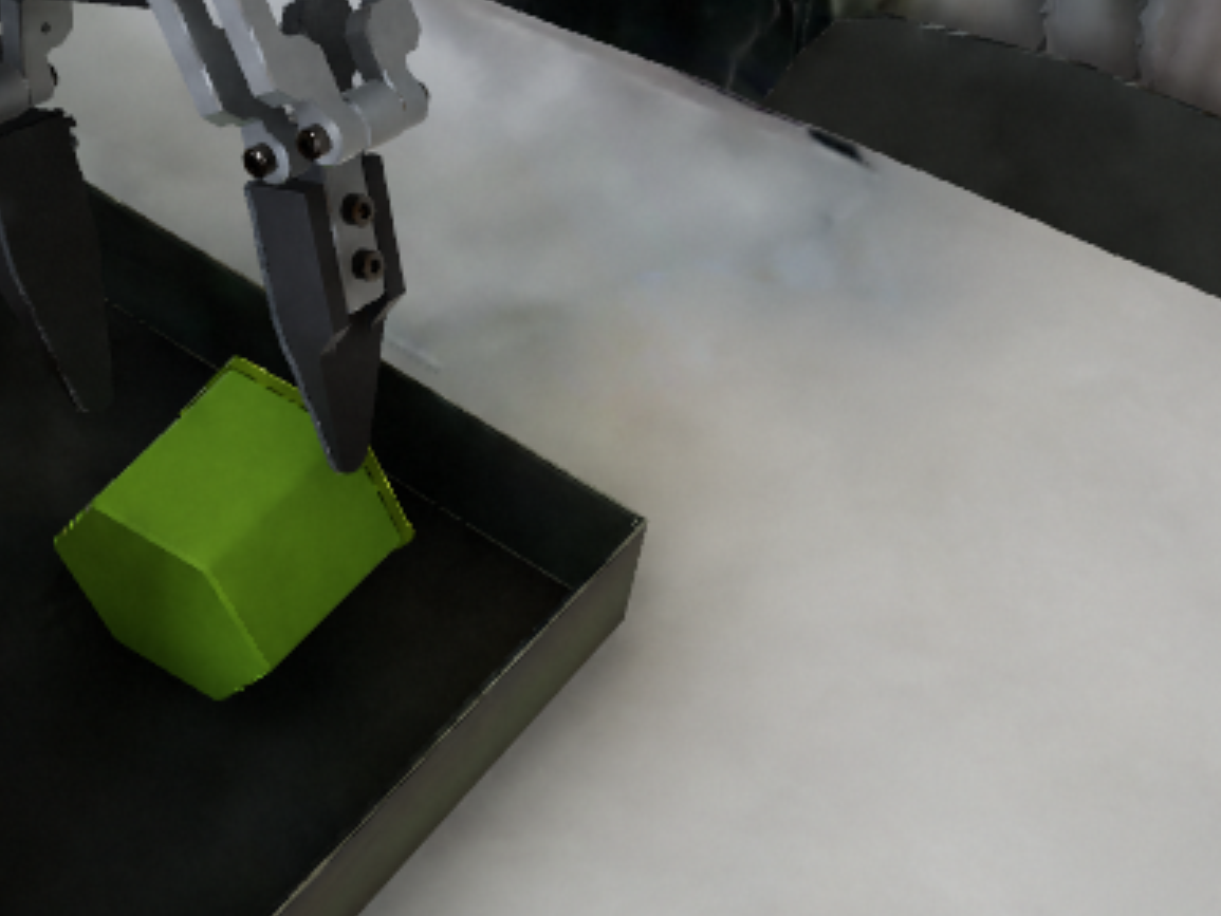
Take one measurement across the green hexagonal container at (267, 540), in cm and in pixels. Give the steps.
Real span ≈ 4.7 cm
Opposite edges: (141, 453), (315, 627)
Apparent span = √((315 − 141)² + (627 − 453)²) = 246 px
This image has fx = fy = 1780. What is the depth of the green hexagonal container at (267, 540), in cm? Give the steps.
Distance from the camera = focal length × real span / apparent span = 1780 × 4.7 / 246 = 34.0 cm
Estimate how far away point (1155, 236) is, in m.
0.819
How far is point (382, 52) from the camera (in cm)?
29.2
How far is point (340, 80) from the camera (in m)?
0.302
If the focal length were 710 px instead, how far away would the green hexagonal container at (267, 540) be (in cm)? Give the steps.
Distance from the camera = focal length × real span / apparent span = 710 × 4.7 / 246 = 13.6 cm
